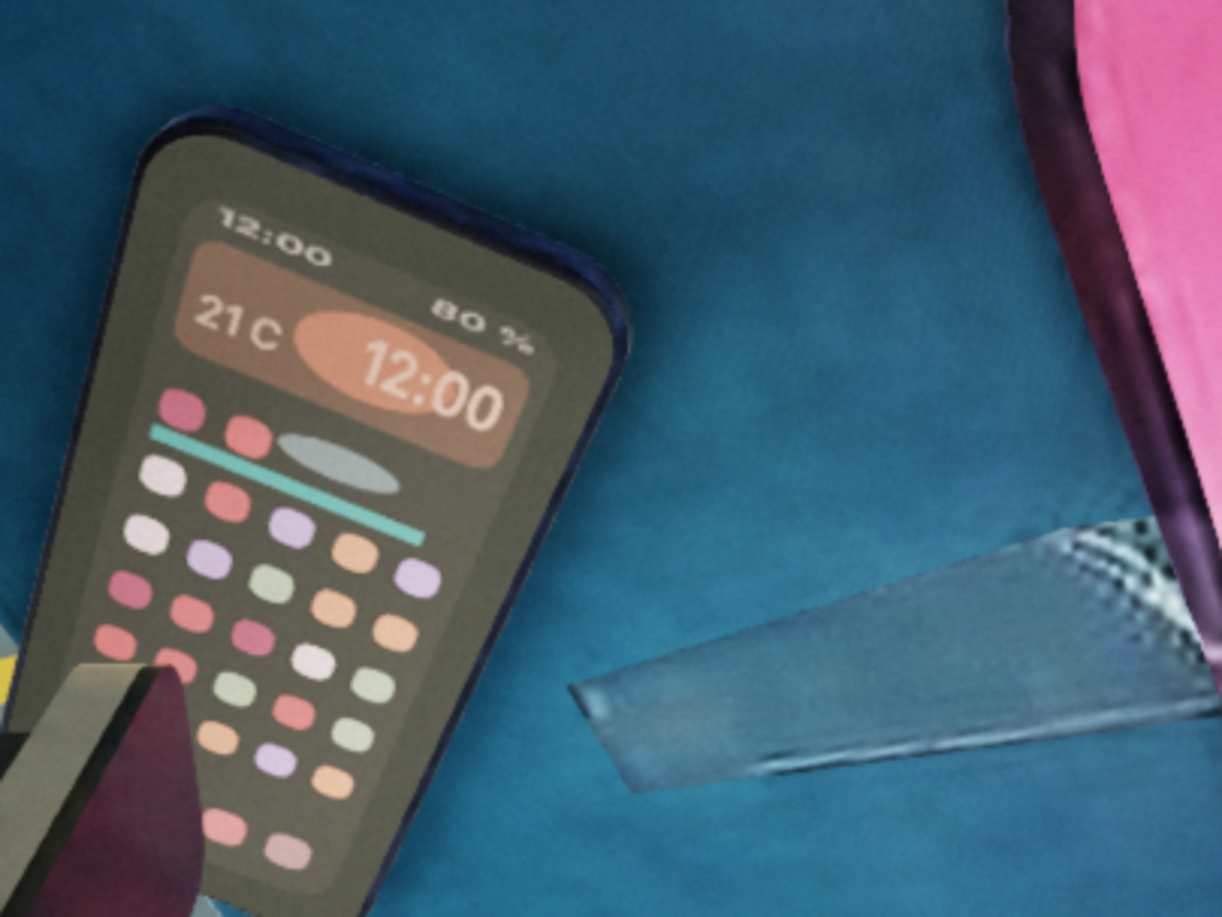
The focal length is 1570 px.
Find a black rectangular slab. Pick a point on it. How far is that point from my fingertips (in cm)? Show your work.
Where the fingertips would meet: pixel (724, 718), depth ≈ 13.1 cm
Black rectangular slab: pixel (339, 345), depth ≈ 25.7 cm
Forward = object depth − fingertip depth = 25.7 − 13.1 = 12.6 cm
Right of the fingertips ≈ -5.9 cm
Down from the fingertips ≈ -3.8 cm
Distance = √(forward² + right² + down²) = √(12.6² + (-5.9)² + (-3.8)²) = 14.4 cm
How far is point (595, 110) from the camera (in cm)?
24.1
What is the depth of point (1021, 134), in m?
0.235
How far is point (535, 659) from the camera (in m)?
0.299
